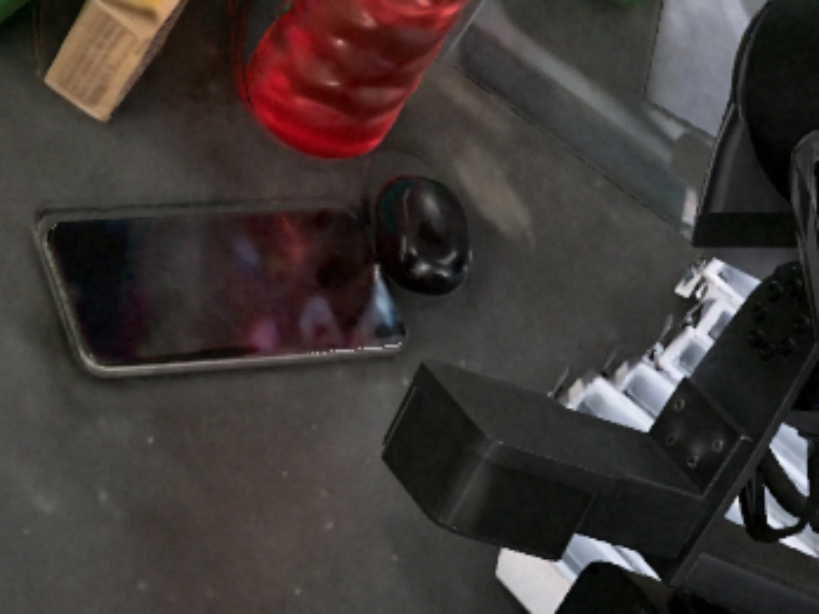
From the image, the width of the glossy black ovoid is estimated at 0.05 m.
The estimated depth of the black phone from the camera is 1.33 m.
